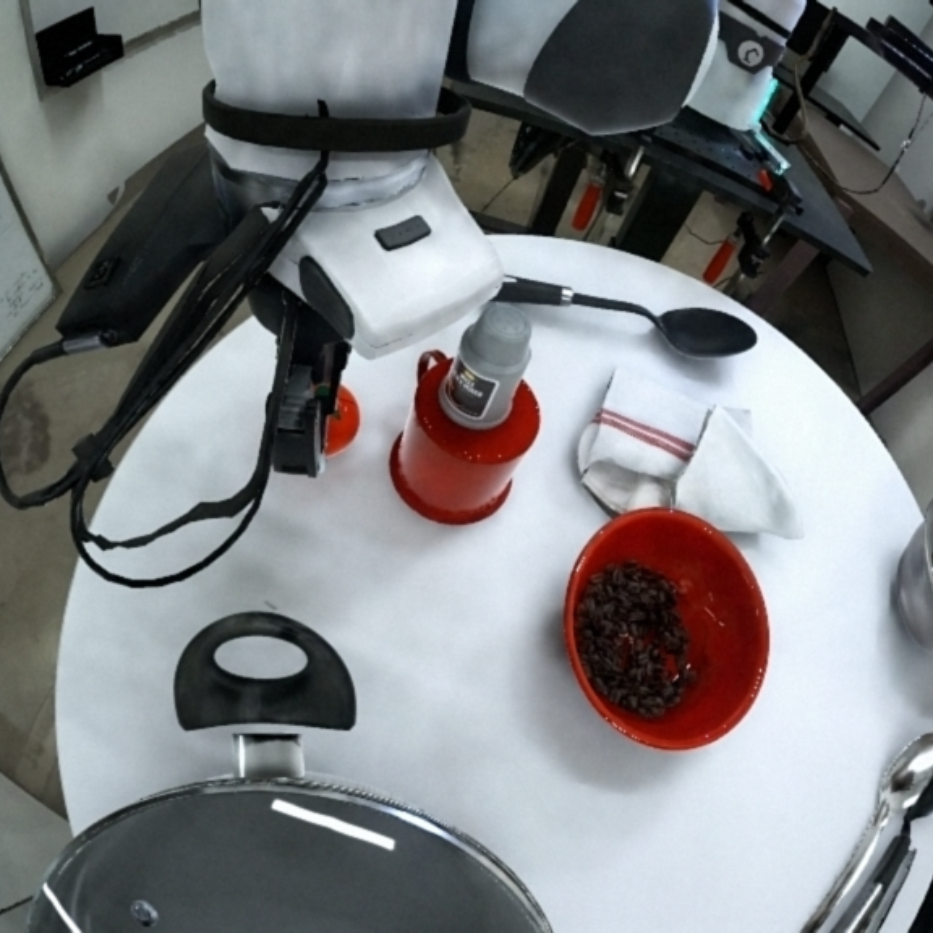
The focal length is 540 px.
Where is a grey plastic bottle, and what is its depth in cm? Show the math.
Pixel: (488, 374)
Edges: (456, 352), (519, 380)
Size in the image = √((519 - 456)² + (380 - 352)²) = 69 px
True size ≈ 3.7 cm
Distance from the camera = focal length × true size / size in the image = 540 × 3.7 / 69 = 29.0 cm
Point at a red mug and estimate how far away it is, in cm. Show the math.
Pixel: (421, 465)
Edges: (406, 425), (519, 464)
Size in the image = √((519 - 406)² + (464 - 425)²) = 120 px
True size ≈ 7.4 cm
Distance from the camera = focal length × true size / size in the image = 540 × 7.4 / 120 = 33.3 cm
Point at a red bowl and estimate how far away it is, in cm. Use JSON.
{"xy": [721, 664], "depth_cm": 33.8}
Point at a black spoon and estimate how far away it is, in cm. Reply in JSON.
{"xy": [689, 328], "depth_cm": 52.1}
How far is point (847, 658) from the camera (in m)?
0.388
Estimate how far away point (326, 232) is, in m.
0.167
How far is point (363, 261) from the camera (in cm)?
16.9
